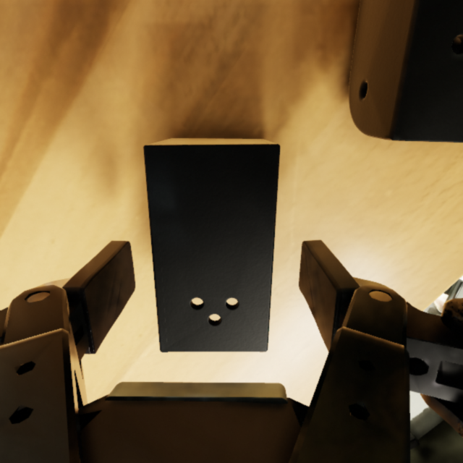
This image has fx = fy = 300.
the spot at x=156, y=51 fingertip range (cm) = 9.0
tool-frame up/down offset to the spot at x=87, y=32 (cm; positive means up) = 8.8
measured fingertip distance to the spot at x=60, y=226 (cm) = 8.6
the spot at x=87, y=32 camera depth (cm) = 12.2
end effector lateral offset to the spot at x=87, y=32 (cm; use signs: + is left) = 5.3
